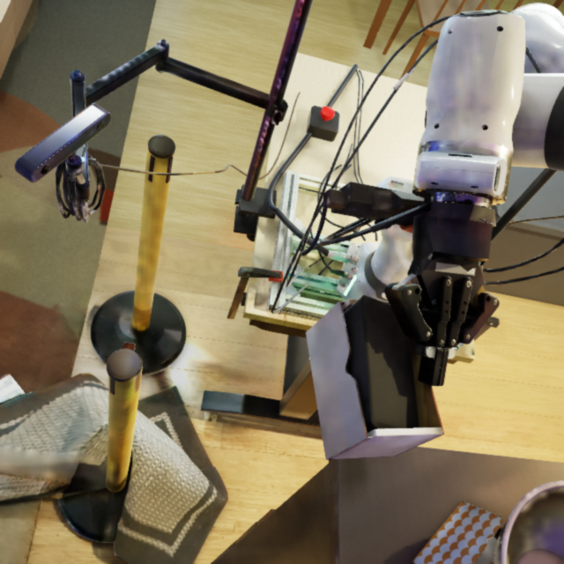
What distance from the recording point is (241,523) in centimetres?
202.2

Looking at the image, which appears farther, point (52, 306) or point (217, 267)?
point (217, 267)

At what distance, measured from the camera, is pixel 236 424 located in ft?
7.187

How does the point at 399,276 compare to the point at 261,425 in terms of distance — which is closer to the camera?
the point at 399,276

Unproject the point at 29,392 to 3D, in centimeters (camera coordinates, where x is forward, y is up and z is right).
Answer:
(206.2, -37.6, -85.7)

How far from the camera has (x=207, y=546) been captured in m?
1.960

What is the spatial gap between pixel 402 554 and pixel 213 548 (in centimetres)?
149.3

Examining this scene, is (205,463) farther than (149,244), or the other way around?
(205,463)

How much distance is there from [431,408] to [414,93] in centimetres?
165.6

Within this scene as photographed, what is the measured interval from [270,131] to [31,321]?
1282 mm

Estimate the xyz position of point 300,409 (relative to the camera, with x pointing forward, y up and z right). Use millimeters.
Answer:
(2027, -425, 63)

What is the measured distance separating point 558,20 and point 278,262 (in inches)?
33.54

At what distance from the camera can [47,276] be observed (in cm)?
230.1

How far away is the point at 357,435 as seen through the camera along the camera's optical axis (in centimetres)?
55.6

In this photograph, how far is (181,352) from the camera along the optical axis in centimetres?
227.3

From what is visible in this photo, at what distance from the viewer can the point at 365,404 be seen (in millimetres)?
558

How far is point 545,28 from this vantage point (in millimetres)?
761
